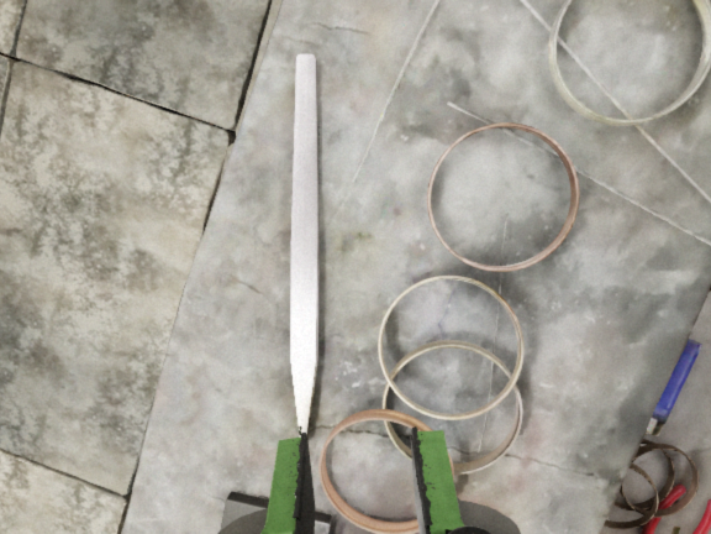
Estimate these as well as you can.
Find the depth of the copper-coloured ring at x=341, y=506.
The camera sees the copper-coloured ring at x=341, y=506 at a depth of 10.2 in.

Need to know how much deeper the brown ring at x=653, y=511 is than the pale beige ring at x=709, y=25.
The distance from the camera to the brown ring at x=653, y=511 exceeds that to the pale beige ring at x=709, y=25 by 8.9 in.

Measure how far the copper-coloured ring at x=341, y=506 and the brown ring at x=653, y=511 are from each other.
The estimated distance from the brown ring at x=653, y=511 to the copper-coloured ring at x=341, y=506 is 12.4 in.

Say which is more distant from the camera: pixel x=349, y=214 or pixel x=425, y=470.
Checking pixel x=349, y=214 against pixel x=425, y=470, the farther from the camera turns out to be pixel x=349, y=214.

What is the Euclidean distance between the pale beige ring at x=709, y=25 and the long pointed strip at x=304, y=364?
Measured point to point, the pale beige ring at x=709, y=25 and the long pointed strip at x=304, y=364 are 8.4 in apart.

Judging from the image, how far is pixel x=84, y=344 from pixel x=485, y=262?
The segment joining pixel x=84, y=344 and pixel x=485, y=262 has a length of 8.1 in.

Which has the larger depth value, pixel x=485, y=262 or pixel x=84, y=344?
Of pixel x=485, y=262 and pixel x=84, y=344, the one sitting further away is pixel x=84, y=344.

How far from the camera would you say the long pointed strip at x=304, y=364 is?
Relative to the camera, the long pointed strip at x=304, y=364 sits at a depth of 9.7 in.

